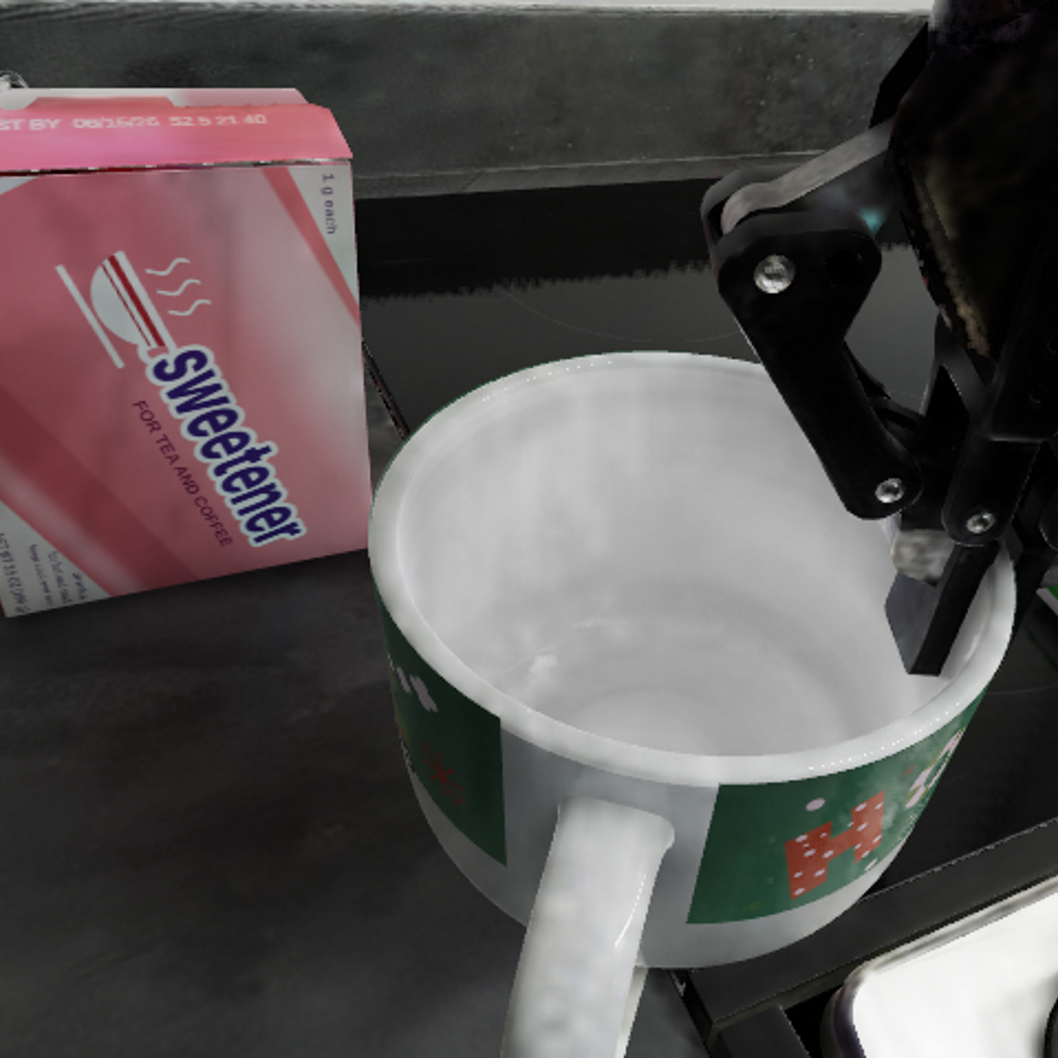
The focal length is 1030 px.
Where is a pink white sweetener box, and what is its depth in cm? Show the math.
Location: (142, 386)
Opposite edges: (92, 88), (121, 594)
Apparent span = sqrt((121 - 92)^2 + (594 - 88)^2) = 507 px
Actual span: about 16.1 cm
Depth = focal length * actual span / apparent span = 1030 * 16.1 / 507 = 32.7 cm
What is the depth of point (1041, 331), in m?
0.154
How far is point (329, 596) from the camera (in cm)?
37.0
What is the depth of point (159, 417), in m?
0.322
